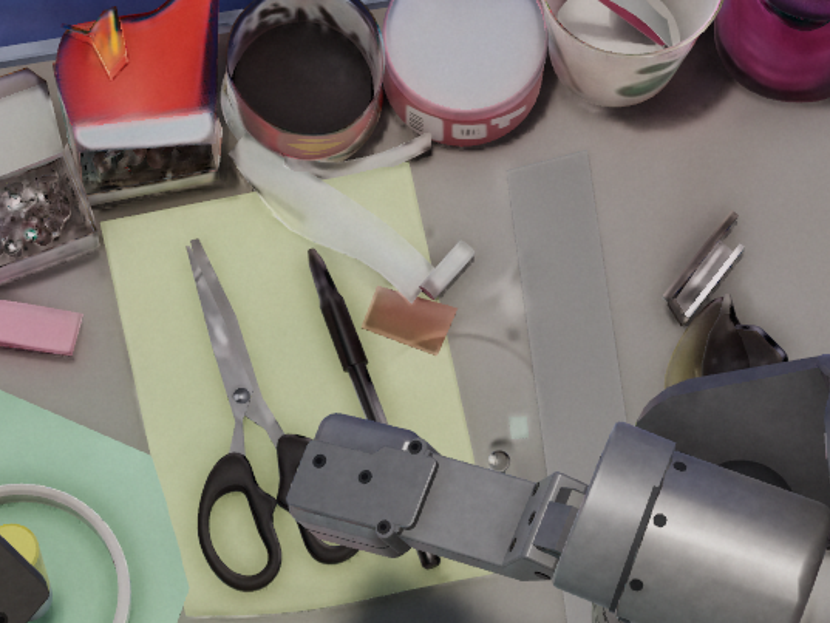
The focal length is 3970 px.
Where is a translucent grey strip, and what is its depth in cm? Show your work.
Position in the image: (589, 385)
Endpoints: (527, 325), (610, 314)
Span in the image = √((610 − 527)² + (325 − 314)²) = 84 px
True span ≈ 3.4 cm
Depth = focal length × true span ÷ span in the image = 3970 × 3.4 ÷ 84 = 160.7 cm
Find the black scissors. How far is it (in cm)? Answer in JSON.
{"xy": [226, 356], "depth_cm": 157.8}
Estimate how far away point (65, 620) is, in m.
1.552
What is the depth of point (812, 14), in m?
1.537
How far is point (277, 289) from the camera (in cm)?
159.0
